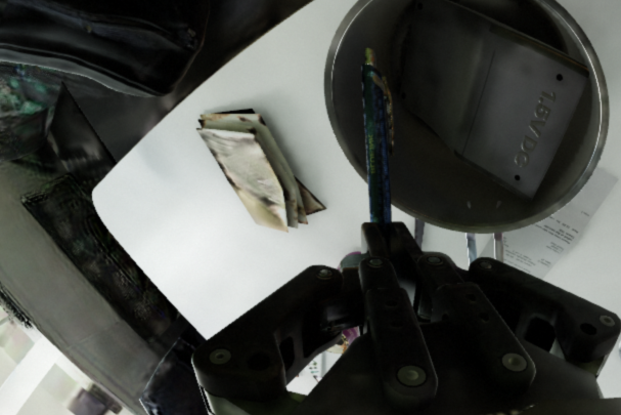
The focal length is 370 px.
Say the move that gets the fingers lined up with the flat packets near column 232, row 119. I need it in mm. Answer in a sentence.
You'd go 121 mm to the left and 27 mm up.
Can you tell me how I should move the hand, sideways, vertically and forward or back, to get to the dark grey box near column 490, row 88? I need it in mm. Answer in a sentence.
The move is 80 mm to the right, 74 mm up and 64 mm forward.
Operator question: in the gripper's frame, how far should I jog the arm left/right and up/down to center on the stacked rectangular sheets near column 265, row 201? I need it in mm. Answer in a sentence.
In the gripper's own frame, pointing the fingers straight at the stacked rectangular sheets near column 265, row 201 calls for a shift of 88 mm to the left and 79 mm down.
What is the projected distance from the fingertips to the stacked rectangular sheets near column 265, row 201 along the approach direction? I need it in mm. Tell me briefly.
285 mm or so.
